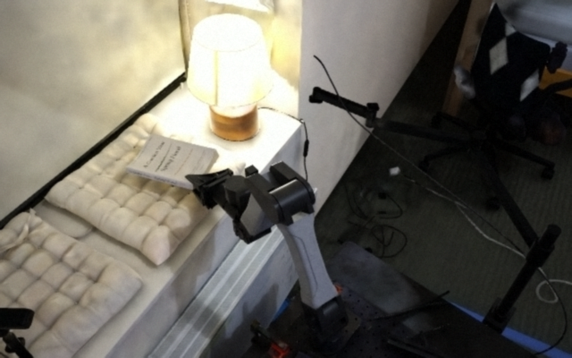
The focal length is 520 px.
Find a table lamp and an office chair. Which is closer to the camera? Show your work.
Table lamp: at (221, 74), depth ≈ 145.7 cm
Office chair: at (502, 98), depth ≈ 221.0 cm
Comparison: 145.7 < 221.0
Closer to the camera: table lamp
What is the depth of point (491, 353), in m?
1.197
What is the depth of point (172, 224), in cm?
136.0
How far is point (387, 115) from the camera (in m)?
2.996
